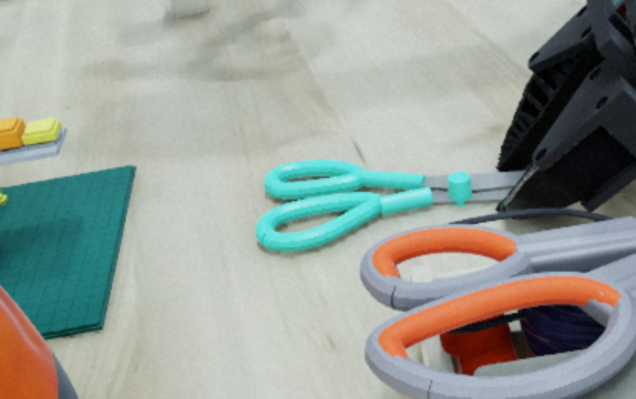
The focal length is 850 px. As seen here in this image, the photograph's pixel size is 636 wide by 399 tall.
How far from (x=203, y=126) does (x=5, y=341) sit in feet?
0.972

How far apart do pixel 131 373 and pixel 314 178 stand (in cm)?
17.0

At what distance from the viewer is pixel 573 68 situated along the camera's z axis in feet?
1.410

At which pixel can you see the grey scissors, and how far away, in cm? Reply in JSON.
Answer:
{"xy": [538, 263], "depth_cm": 27.1}

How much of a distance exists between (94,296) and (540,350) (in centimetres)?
23.6

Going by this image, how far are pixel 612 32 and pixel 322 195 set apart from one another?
0.602 ft

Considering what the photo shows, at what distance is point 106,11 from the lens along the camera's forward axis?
0.844m

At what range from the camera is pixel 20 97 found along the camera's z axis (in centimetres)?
68.5

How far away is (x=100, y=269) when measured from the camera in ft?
1.467

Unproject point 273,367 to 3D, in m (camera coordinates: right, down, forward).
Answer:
(-0.018, 0.072, 0.365)

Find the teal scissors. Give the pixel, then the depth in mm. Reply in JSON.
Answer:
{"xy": [337, 184], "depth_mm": 475}

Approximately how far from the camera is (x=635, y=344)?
234 mm

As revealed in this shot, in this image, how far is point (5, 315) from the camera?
0.325m

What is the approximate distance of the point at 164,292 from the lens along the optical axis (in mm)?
427

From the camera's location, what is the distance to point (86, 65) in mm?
725

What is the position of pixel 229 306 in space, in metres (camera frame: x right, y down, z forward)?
(-0.041, 0.051, 0.408)
